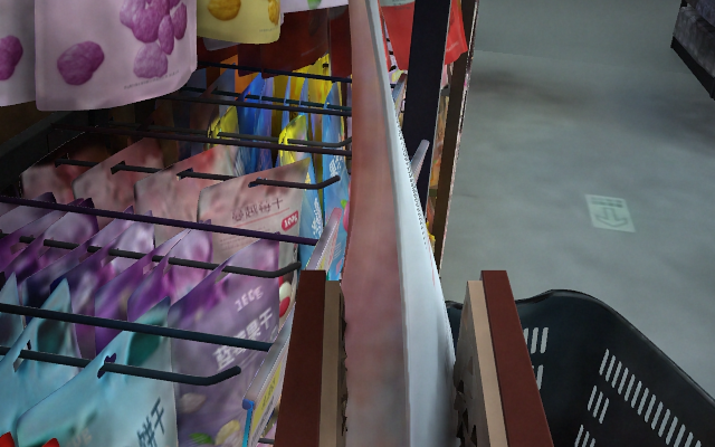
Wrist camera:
please estimate depth for the spot at (237, 292)
Answer in centimetres. Round it.
Estimated at 60 cm.
How far back from the lens is the snack rack located at (26, 139) (centimetres)? Round it.
Maybe 69 cm.
Need to know the nearer one: the black shopping basket located at (571, 352) or the spot at (701, 398).
Going with the spot at (701, 398).
depth of the spot at (95, 3)
Answer in centimetres. Round it.
It's roughly 49 cm from the lens.
Estimate depth: the spot at (634, 343). Answer in centimetres. Round it.
About 135 cm.
Please identify which of the spot at (353, 46) and the spot at (45, 94) is nearest the camera.
The spot at (353, 46).
Find the real distance, not the image one, between the snack rack located at (26, 139) and the black shopping basket located at (571, 352). Answer in centimetres. Round it.
They're about 107 cm apart.
Given 300 cm, is the spot at (695, 429) nearer the camera than that? Answer yes or no.
Yes.
